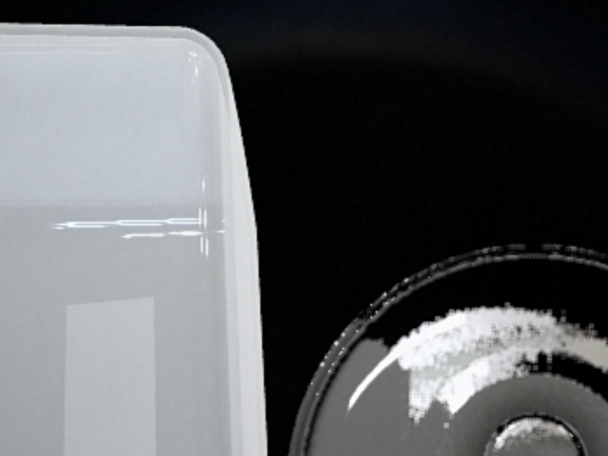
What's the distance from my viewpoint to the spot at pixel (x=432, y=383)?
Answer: 23.1 centimetres
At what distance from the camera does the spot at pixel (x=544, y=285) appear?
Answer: 23.7 centimetres
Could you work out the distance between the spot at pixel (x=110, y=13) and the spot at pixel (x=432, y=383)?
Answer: 10.5 centimetres
